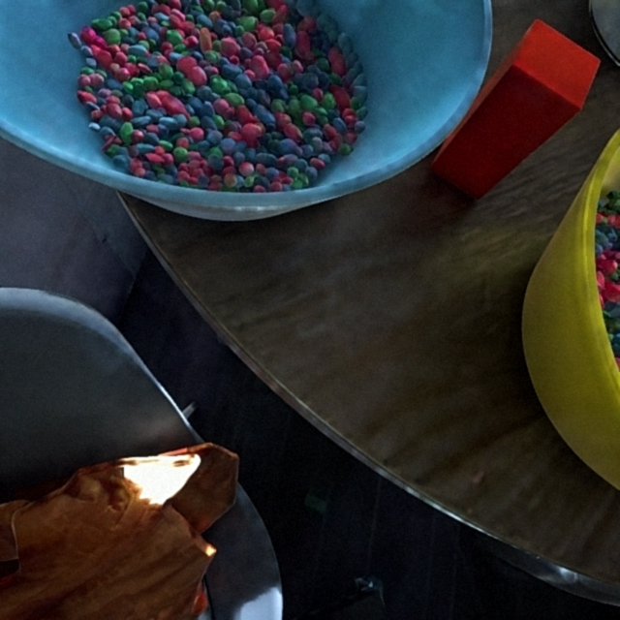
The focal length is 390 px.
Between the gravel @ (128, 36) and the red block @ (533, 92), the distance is 6 inches.
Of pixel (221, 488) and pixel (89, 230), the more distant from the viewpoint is pixel (89, 230).
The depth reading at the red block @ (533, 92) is 5 inches.
